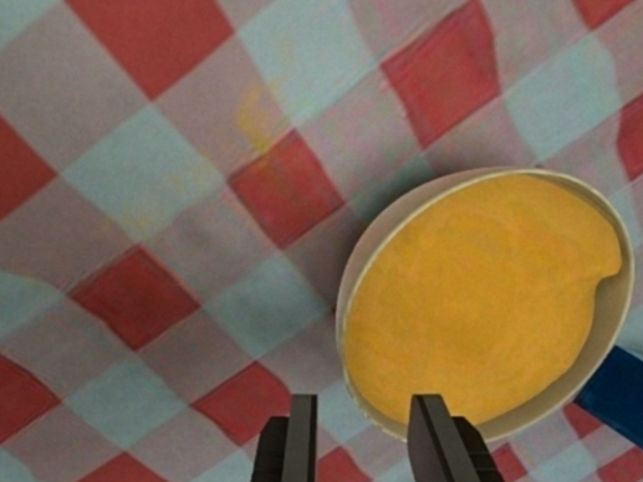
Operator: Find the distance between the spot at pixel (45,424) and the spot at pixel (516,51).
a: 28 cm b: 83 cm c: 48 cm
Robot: a
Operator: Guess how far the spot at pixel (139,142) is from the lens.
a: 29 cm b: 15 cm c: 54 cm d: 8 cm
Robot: b
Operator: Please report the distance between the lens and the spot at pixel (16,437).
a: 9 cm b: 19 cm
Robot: b
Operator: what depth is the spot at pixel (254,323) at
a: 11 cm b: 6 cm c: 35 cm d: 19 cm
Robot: d
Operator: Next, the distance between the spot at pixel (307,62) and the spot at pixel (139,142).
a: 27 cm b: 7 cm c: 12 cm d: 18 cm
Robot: b
